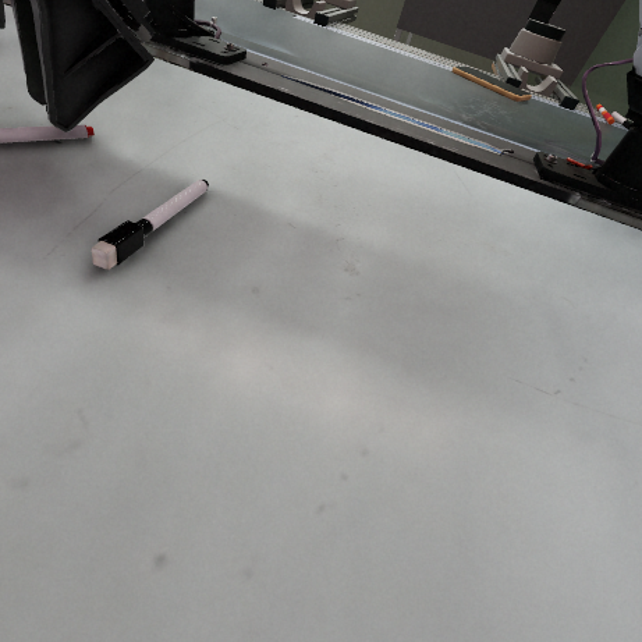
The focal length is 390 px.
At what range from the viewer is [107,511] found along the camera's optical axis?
0.426 feet

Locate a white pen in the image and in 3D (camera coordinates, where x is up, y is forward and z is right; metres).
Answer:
(85, 131), at (0.144, 0.283, -0.179)

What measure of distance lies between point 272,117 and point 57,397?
36.9cm

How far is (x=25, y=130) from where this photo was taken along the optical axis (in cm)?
26.0

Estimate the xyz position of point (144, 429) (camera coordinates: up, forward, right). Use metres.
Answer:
(-0.042, 0.152, -0.070)

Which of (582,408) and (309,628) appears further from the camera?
(582,408)

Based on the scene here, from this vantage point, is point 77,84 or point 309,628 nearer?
point 309,628

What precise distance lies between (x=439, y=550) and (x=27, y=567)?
0.137m

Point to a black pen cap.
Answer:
(113, 245)

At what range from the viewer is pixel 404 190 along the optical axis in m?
0.369

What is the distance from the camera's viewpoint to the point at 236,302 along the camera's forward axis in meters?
0.211

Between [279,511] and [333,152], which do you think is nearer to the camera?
[279,511]

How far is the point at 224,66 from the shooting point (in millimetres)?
485

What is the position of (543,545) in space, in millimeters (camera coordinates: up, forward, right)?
(-89, 164, 88)

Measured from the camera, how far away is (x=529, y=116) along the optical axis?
693 mm

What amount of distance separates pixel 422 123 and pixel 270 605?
53.7 centimetres

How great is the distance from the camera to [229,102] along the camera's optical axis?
16.36 inches

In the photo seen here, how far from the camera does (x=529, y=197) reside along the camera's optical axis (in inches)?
17.26

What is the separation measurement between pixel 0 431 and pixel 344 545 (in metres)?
0.131
